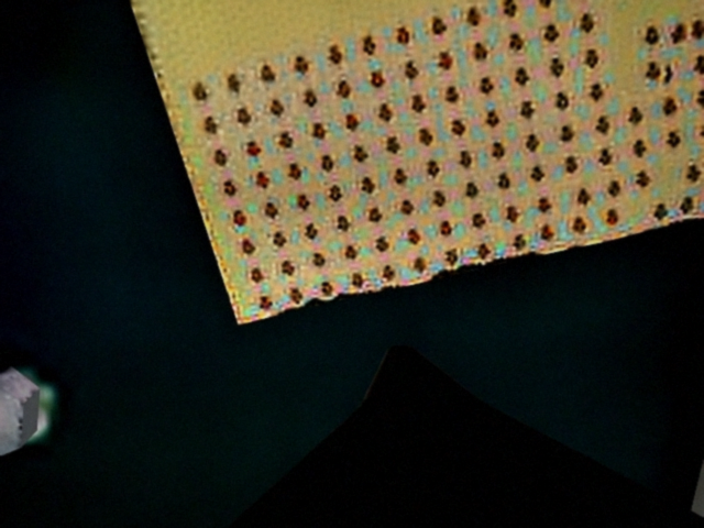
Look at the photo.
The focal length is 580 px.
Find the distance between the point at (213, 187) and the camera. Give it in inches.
5.5 in, roughly.
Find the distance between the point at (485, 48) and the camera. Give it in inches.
5.2 in, roughly.
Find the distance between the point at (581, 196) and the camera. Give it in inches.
5.5 in, roughly.
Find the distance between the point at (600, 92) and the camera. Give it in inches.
5.3 in, roughly.
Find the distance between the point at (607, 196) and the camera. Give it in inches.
5.5 in, roughly.
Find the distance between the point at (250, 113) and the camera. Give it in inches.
5.3 in, roughly.
